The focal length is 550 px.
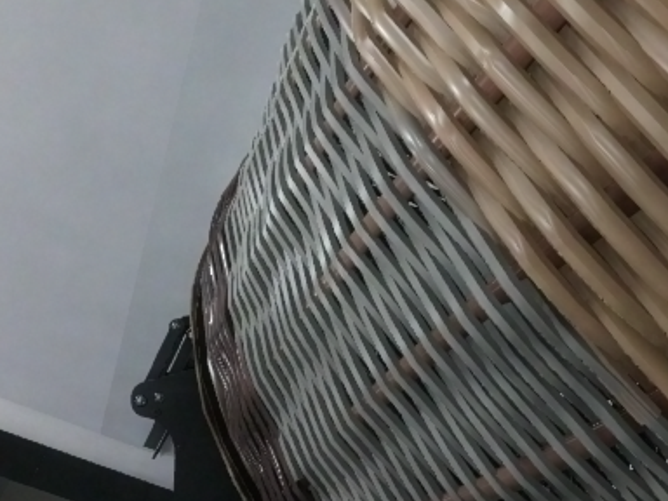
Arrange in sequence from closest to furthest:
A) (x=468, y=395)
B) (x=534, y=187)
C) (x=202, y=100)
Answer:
(x=534, y=187)
(x=468, y=395)
(x=202, y=100)

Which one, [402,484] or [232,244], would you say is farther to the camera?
[232,244]

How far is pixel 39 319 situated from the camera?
1324 millimetres

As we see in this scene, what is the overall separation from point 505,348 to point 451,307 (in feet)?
0.051

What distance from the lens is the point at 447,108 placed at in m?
0.125

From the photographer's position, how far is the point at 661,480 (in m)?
0.126

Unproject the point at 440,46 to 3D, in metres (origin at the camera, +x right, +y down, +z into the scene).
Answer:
(0.024, -0.046, 0.126)

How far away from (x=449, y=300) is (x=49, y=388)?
1823 millimetres

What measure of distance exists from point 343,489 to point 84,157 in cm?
82.0

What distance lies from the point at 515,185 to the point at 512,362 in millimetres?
42

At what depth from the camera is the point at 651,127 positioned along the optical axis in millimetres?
100

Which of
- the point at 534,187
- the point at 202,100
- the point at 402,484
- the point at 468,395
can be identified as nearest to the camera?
the point at 534,187

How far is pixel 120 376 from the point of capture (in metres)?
1.476

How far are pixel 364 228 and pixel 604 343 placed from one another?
63mm

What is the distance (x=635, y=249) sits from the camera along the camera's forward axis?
0.354ft

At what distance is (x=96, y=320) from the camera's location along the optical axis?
126.6 cm

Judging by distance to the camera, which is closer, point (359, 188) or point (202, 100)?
point (359, 188)

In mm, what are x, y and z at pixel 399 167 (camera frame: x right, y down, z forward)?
(16, -20, 134)

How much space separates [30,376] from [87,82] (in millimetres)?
1204

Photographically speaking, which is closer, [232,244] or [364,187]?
[364,187]

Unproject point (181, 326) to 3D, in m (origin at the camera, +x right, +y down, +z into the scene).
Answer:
(-0.081, 0.040, 0.289)

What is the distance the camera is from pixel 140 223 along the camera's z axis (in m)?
0.961

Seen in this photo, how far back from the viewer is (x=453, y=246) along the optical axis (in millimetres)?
131
